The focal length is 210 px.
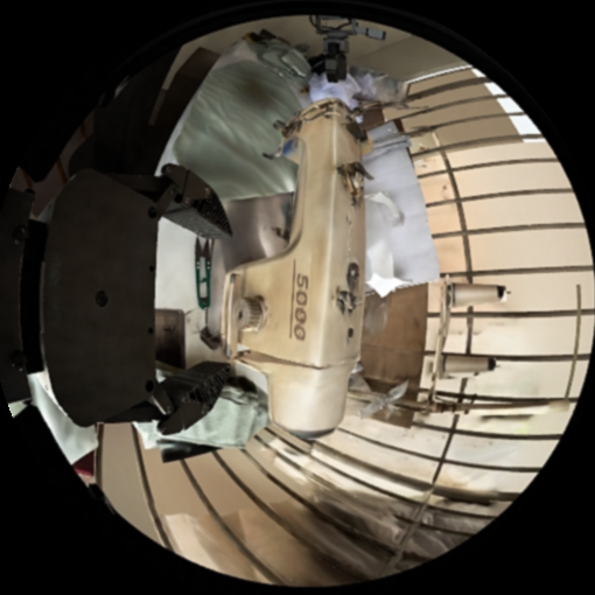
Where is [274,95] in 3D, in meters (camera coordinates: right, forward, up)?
(-0.070, 0.440, 0.620)

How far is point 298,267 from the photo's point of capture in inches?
9.85

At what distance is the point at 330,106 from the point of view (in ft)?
0.84

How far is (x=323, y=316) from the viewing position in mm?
229

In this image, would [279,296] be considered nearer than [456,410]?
Yes

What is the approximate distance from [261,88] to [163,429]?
29.97 inches

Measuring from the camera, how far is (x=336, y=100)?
25.3 cm

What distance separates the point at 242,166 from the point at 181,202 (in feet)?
1.19

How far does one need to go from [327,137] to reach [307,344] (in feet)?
0.94

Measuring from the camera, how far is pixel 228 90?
334mm

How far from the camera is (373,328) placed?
1.960ft

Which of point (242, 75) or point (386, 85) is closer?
point (242, 75)

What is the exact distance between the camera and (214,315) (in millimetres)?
355

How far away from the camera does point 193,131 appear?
296 millimetres

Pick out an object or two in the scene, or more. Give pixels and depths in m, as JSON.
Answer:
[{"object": "thread cone", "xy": [453, 368], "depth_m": 0.342}, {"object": "green handled thread snips", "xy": [205, 253], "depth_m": 0.342}, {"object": "thread stand", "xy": [469, 408], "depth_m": 0.310}, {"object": "cream sewing machine", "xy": [329, 146], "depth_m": 0.243}]

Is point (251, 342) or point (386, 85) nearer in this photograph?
point (251, 342)

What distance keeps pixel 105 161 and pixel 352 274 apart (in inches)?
36.93

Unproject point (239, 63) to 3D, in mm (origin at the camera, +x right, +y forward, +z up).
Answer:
(-174, 342, 705)
